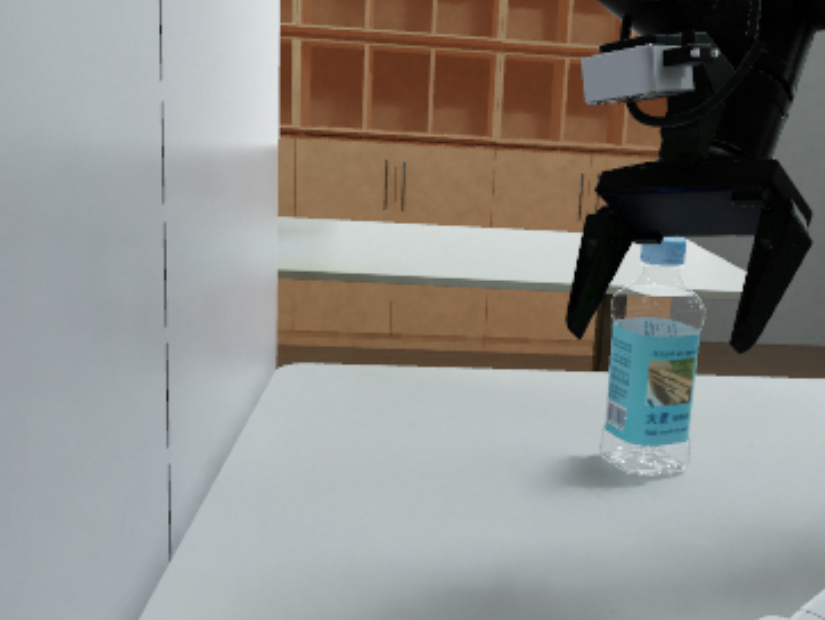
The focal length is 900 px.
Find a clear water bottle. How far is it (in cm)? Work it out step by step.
Position in the image: (652, 427)
Endpoints: (645, 476), (661, 267)
Apparent span = √((661 - 645)² + (476 - 267)²) = 210 px
Real span ≈ 15.2 cm
Distance = focal length · real span / apparent span = 900 · 15.2 / 210 = 65.1 cm
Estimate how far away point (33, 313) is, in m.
0.31
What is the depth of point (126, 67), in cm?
40.0
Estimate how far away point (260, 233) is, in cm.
77.8
